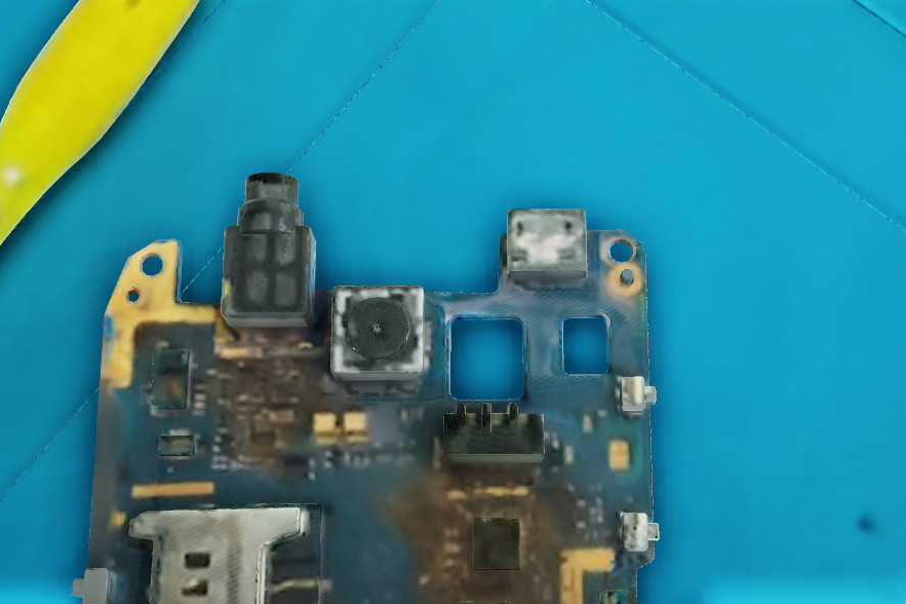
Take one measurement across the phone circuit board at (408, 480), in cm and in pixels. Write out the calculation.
Real size ≈ 5.5 cm
Opposite edges: (93, 480), (652, 480)
Size in pixels = 652 - 93 = 559 px
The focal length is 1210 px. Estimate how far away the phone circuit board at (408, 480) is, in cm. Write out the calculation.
Depth = focal length · real size / size in pixels = 1210 · 5.5 / 559 = 11.9 cm
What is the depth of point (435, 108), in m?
0.146
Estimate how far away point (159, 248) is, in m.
0.125
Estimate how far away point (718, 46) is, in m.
0.148
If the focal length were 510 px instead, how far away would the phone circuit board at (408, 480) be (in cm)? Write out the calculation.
Depth = focal length · real size / size in pixels = 510 · 5.5 / 559 = 5.0 cm
